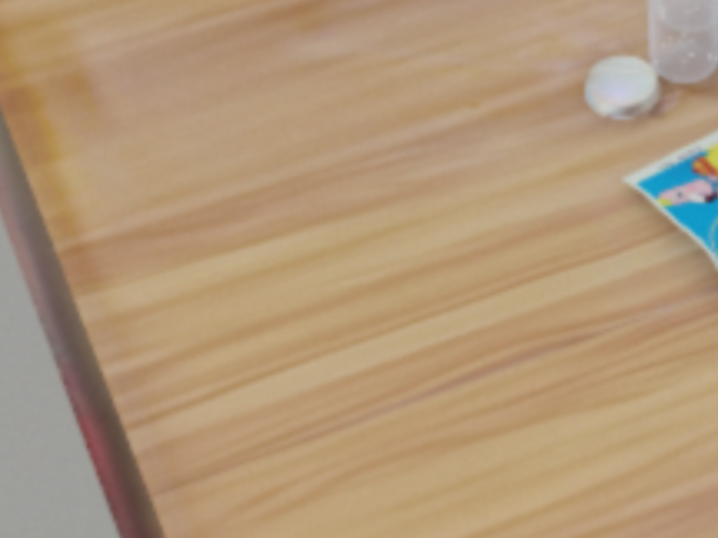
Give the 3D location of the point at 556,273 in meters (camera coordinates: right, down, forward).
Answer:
(0.140, 0.003, 1.693)

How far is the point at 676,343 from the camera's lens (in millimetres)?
1640

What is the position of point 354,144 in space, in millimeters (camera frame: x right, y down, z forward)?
(-3, -93, 1798)

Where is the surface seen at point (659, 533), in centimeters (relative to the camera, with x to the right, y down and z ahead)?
(19.5, 17.2, 154.1)

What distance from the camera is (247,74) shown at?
1.859 meters

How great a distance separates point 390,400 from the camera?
1639 mm

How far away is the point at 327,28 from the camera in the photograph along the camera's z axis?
6.176 ft

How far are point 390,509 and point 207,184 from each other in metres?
0.332

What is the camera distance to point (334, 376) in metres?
1.658

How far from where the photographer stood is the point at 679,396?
161.0 centimetres

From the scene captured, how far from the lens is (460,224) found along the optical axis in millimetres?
1735

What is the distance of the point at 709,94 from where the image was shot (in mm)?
1789

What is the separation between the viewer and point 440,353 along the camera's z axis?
65.34 inches
